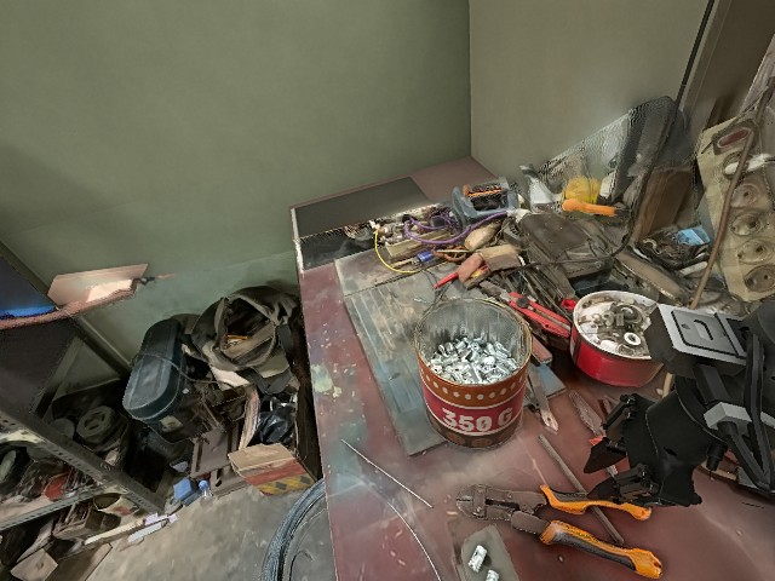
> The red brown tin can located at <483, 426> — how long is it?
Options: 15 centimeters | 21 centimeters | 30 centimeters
21 centimeters
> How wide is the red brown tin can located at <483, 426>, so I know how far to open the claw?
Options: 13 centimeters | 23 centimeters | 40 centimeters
13 centimeters
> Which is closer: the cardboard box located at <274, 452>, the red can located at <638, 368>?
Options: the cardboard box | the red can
the red can
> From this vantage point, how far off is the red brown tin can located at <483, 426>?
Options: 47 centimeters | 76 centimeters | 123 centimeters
47 centimeters
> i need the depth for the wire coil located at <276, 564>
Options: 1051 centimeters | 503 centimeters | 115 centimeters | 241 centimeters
115 centimeters
